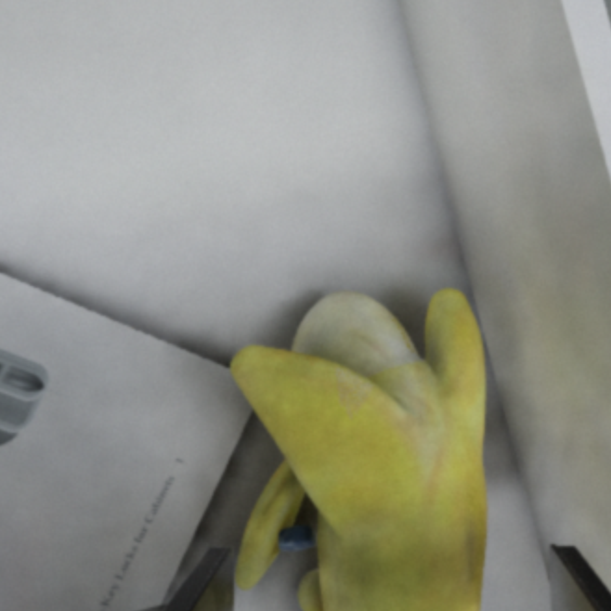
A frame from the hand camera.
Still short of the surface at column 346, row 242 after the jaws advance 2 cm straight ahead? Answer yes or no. Yes
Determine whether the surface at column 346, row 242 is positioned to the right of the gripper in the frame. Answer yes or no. No
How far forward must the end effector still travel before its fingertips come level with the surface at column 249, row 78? 2.7 cm ahead.
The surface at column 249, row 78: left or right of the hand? For the surface at column 249, row 78, it's left.
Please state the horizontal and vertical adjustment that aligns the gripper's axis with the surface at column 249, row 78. It's 5.3 cm to the left and 16.0 cm up.
